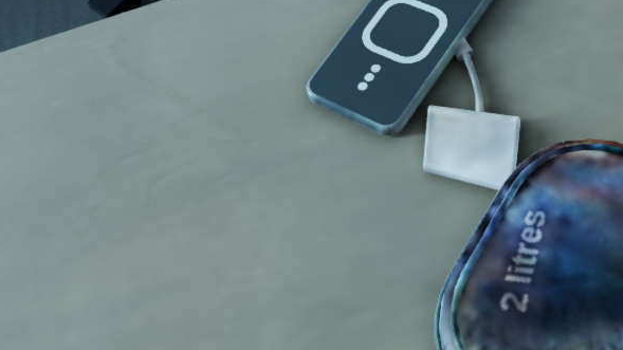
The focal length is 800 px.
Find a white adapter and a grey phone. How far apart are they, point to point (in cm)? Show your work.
White adapter: at (487, 141), depth ≈ 48.7 cm
Grey phone: at (394, 36), depth ≈ 54.0 cm
Offset in the image plane ≈ 8.8 cm
Depth offset = 54.0 - 48.7 = 5.3 cm
Distance = sqrt(offset in the image plane^2 + depth offset^2) = sqrt(8.8^2 + 5.3^2) = 10.3 cm
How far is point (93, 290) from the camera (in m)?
0.509
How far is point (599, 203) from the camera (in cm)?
41.4
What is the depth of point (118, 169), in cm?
55.1
